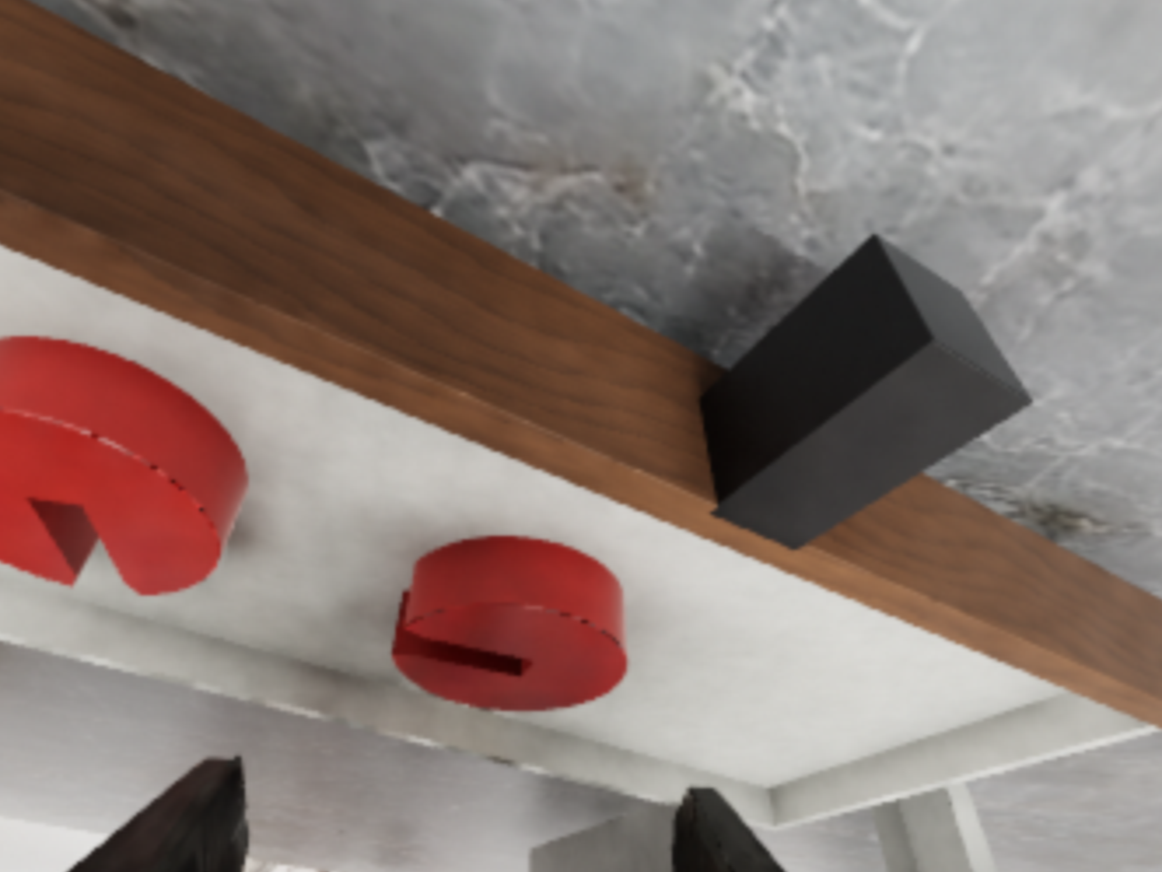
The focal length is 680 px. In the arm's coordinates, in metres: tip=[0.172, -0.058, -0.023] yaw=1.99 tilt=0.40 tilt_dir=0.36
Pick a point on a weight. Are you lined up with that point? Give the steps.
Weight: at (558, 621)
Spot straight below the gripper: (480, 628)
Offset right in the image ≈ 0.012 m
Offset up in the image ≈ 0.005 m
Image right, in the arm's axes = (cos(yaw), sin(yaw)) = (cos(1.99), sin(1.99)) = (-0.407, 0.913)
Image up, in the arm's axes = (-sin(yaw), cos(yaw)) = (-0.913, -0.407)
Move = offset right × image right + offset up × image up = 0.012 × (-0.407, 0.913) + 0.005 × (-0.913, -0.407) = (-0.009, 0.009) m
New position = tip + move = (0.172, -0.058) + (-0.009, 0.009) = (0.163, -0.049) m
Length of the move = √((-0.009)² + 0.009²) = 0.013 m
Lined up (within 0.02 m)? 0.013 < 0.02, so yes
